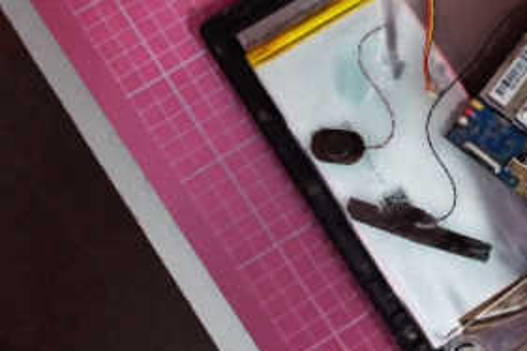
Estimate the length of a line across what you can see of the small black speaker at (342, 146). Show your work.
Real span ≈ 2.5 cm
Opposite edges: (311, 143), (365, 149)
Apparent span = √((365 - 311)² + (149 - 143)²) = 54 px
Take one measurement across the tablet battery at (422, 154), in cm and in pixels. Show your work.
Real span ≈ 16.6 cm
Opposite edges: (326, 3), (511, 292)
Apparent span = √((511 - 326)² + (292 - 3)²) = 343 px
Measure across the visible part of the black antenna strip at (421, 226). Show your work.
Real span ≈ 7.0 cm
Opposite edges: (349, 200), (491, 252)
Apparent span = √((491 - 349)² + (252 - 200)²) = 151 px
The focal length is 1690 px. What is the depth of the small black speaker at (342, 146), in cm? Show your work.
Depth = focal length · real span / apparent span = 1690 · 2.5 / 54 = 78.2 cm
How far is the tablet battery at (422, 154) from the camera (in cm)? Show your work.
Depth = focal length · real span / apparent span = 1690 · 16.6 / 343 = 81.8 cm
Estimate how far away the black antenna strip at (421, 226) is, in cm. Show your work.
Depth = focal length · real span / apparent span = 1690 · 7.0 / 151 = 78.3 cm
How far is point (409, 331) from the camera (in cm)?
77.3
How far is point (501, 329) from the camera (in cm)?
77.8
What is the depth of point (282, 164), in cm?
79.6
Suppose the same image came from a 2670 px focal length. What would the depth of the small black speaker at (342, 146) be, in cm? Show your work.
Depth = focal length · real span / apparent span = 2670 · 2.5 / 54 = 123.6 cm
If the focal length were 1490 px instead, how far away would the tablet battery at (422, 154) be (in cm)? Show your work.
Depth = focal length · real span / apparent span = 1490 · 16.6 / 343 = 72.1 cm
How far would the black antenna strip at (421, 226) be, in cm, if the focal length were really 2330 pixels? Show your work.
Depth = focal length · real span / apparent span = 2330 · 7.0 / 151 = 108.0 cm
